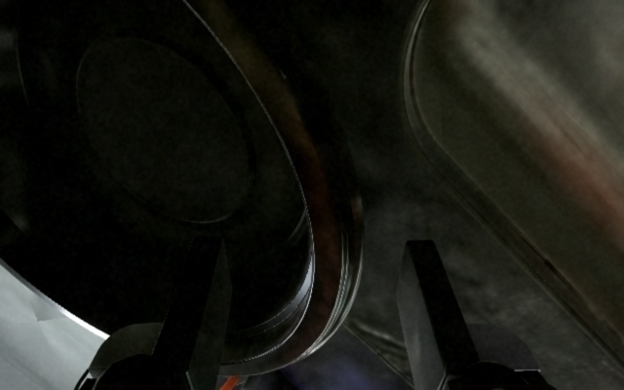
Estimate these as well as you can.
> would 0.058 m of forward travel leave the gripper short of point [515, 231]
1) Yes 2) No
2) No
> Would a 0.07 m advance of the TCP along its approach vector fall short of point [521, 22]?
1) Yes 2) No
1) Yes
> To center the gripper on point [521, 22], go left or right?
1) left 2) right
2) right
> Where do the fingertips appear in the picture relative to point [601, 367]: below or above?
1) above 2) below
1) above
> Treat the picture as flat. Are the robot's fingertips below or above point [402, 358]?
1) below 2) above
2) above
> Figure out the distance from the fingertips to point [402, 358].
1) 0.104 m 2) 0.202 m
1) 0.104 m
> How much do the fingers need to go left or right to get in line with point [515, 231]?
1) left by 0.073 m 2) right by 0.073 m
2) right by 0.073 m
